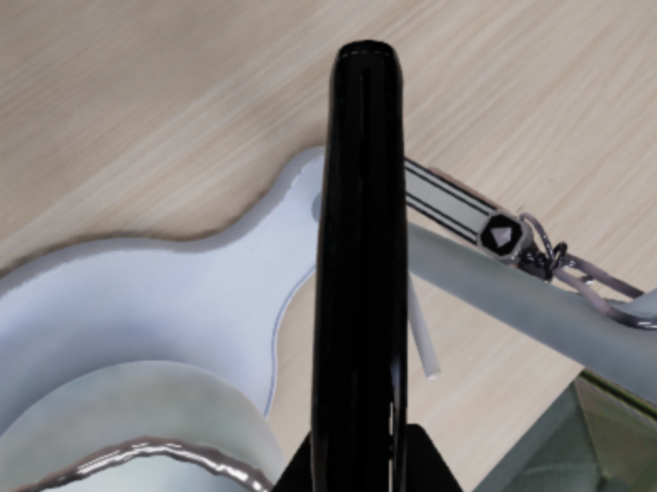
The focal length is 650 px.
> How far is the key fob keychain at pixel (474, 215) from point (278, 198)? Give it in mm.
110 mm
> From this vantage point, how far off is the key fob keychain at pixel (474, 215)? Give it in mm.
248 mm
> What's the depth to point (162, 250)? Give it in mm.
293 mm
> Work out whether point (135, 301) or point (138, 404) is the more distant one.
point (135, 301)
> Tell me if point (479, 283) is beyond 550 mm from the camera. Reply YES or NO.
NO
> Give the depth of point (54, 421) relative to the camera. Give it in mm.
235 mm
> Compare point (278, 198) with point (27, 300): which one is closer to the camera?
point (27, 300)
